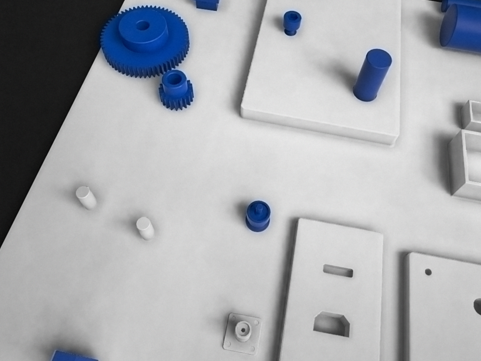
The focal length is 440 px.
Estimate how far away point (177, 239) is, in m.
0.255
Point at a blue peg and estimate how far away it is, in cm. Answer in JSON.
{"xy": [362, 85], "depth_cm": 29.0}
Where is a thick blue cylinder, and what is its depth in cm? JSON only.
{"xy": [469, 29], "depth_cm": 32.6}
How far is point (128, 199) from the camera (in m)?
0.265
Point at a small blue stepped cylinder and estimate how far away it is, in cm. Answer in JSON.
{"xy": [259, 208], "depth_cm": 24.6}
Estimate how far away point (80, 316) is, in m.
0.230
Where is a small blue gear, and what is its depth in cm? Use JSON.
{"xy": [180, 94], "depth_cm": 29.3}
